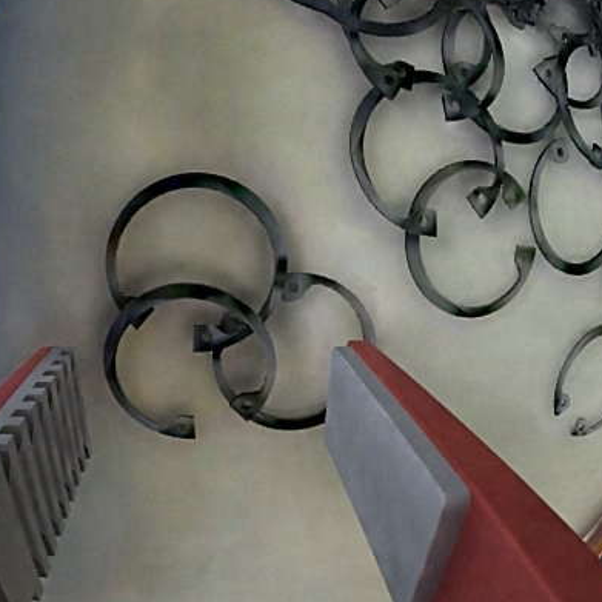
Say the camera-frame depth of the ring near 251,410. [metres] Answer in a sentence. The distance between the lens and the ring near 251,410 is 0.093 m.
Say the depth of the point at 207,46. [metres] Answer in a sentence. The distance between the lens and the point at 207,46 is 0.079 m.
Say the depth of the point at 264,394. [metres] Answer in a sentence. The distance between the lens and the point at 264,394 is 0.092 m.
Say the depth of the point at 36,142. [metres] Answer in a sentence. The distance between the lens and the point at 36,142 is 0.076 m.
